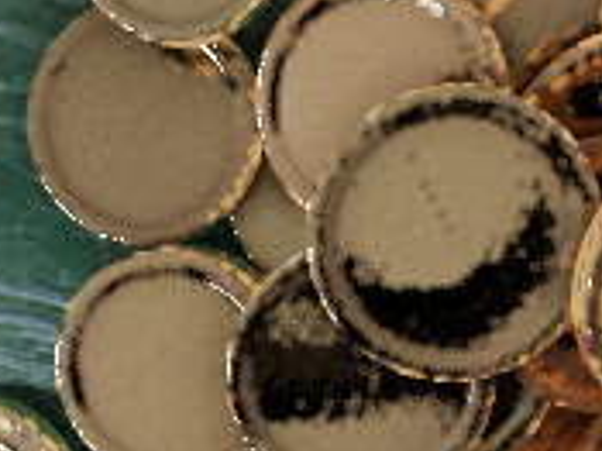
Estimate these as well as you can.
Of point (376,432) and point (146,53), the lower depth value goes to point (376,432).
Of point (493,218) and point (242,84), the lower depth value goes to point (493,218).
The camera's distance to point (442,8) comes out to 244 mm.
The camera is separated from point (156,342) by 273 mm.
